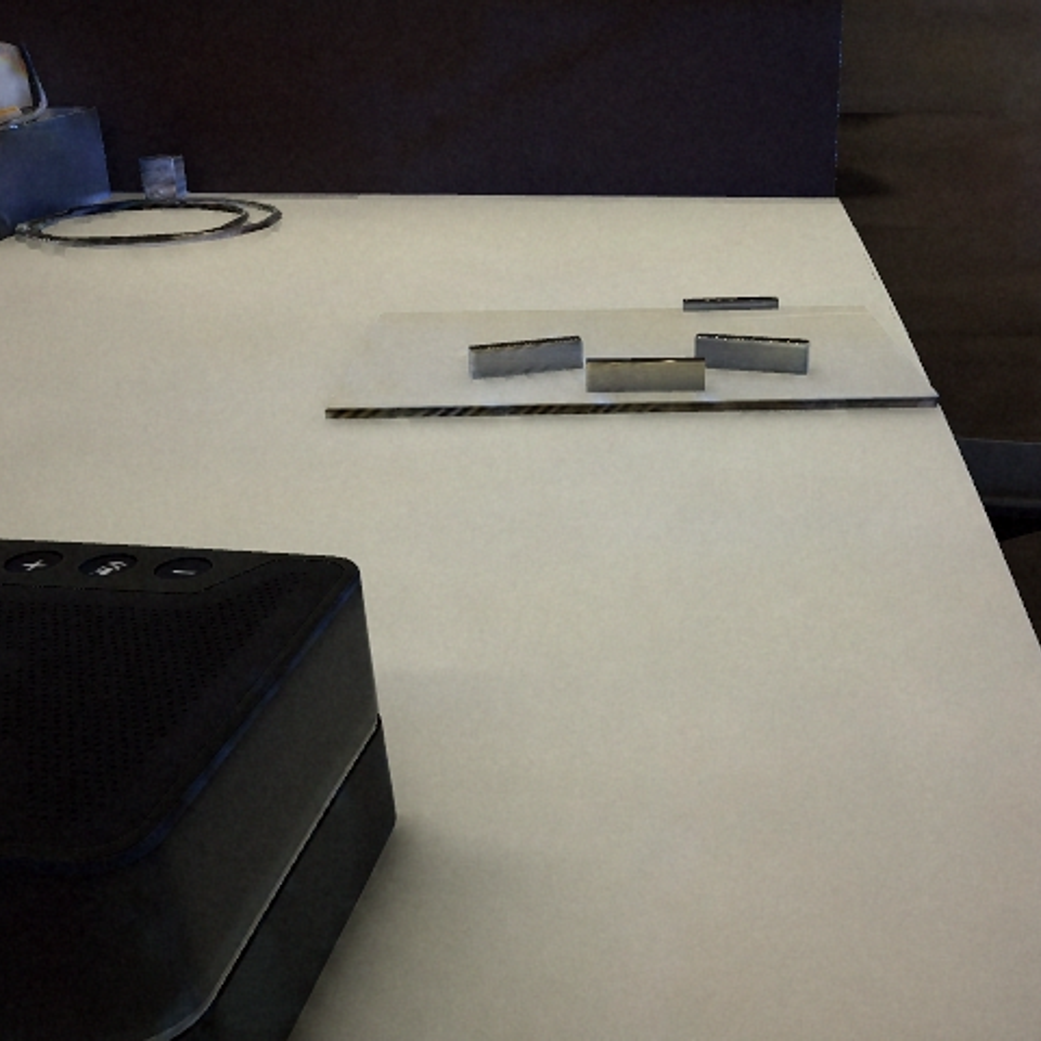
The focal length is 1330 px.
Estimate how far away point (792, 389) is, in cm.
66.2
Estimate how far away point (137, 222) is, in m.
1.137
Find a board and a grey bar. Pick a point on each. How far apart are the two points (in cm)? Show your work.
Board: at (426, 348), depth: about 73.4 cm
Grey bar: at (536, 352), depth: about 68.4 cm
Difference in the image plane: about 6.7 cm
Depth difference = 73.4 - 68.4 = 5.0 cm
Distance = sqrt(difference in the image plane^2 + depth difference^2) = sqrt(6.7^2 + 5.0^2) = 8.4 cm
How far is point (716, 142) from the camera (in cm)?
125.6
